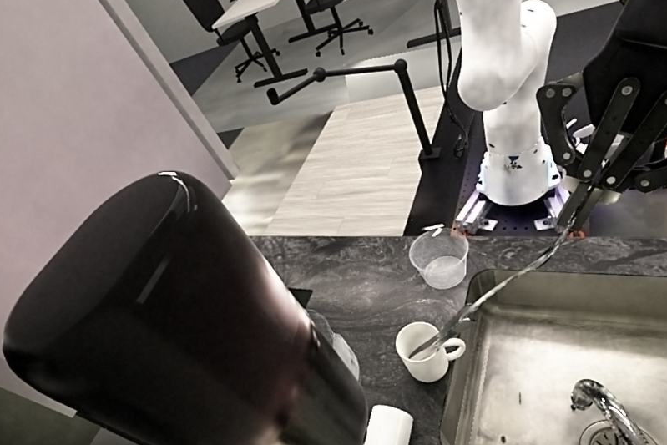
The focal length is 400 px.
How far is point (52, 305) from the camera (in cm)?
18.2
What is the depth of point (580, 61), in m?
1.30
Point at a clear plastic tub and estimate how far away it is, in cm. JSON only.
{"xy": [435, 258], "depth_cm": 89.4}
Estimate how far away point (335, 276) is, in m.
0.99
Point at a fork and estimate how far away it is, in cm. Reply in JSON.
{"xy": [539, 263], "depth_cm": 35.0}
